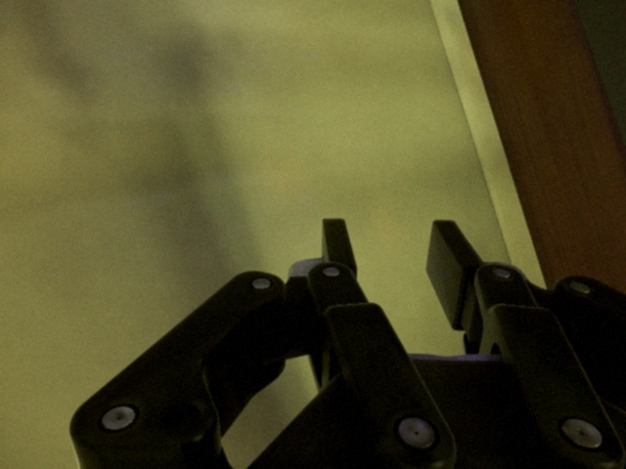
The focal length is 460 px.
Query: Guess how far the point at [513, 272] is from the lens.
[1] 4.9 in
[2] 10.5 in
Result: 1
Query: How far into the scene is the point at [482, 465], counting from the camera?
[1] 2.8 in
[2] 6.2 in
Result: 1
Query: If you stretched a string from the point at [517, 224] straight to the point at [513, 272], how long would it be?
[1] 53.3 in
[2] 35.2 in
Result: 1
